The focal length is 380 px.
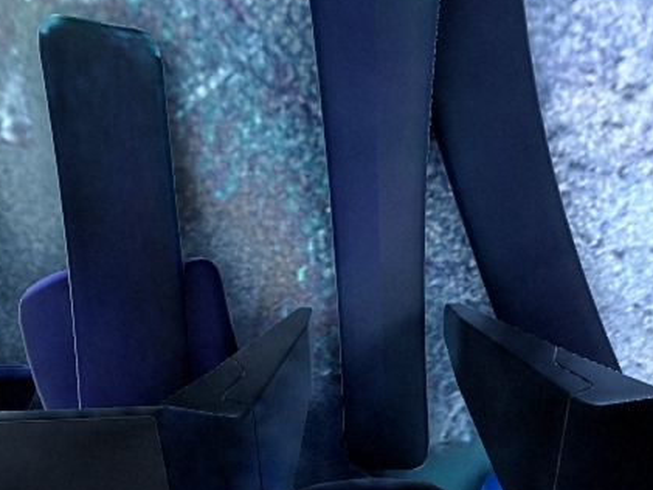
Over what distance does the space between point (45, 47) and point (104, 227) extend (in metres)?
0.041

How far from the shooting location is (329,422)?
133 mm

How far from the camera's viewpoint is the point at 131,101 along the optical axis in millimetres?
96

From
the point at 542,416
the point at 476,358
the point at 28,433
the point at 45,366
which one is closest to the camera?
the point at 28,433

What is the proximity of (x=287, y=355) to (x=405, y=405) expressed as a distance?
0.053m

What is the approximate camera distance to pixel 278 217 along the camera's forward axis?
0.112 metres

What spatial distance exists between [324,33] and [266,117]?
0.034 meters

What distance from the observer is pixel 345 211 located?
9.8cm

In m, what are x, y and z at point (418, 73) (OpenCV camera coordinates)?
(0.020, -0.036, 0.079)

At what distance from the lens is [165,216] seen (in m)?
0.103

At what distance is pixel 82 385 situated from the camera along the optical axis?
0.092 metres

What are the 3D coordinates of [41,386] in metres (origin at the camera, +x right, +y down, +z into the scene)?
(-0.076, 0.038, 0.109)

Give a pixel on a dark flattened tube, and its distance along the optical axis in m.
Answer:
[379,248], 0.102 m

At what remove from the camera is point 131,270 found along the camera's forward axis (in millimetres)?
99

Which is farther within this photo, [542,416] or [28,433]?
[542,416]

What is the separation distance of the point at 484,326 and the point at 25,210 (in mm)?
132

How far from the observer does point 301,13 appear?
0.095 m

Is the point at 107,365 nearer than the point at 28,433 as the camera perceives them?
No
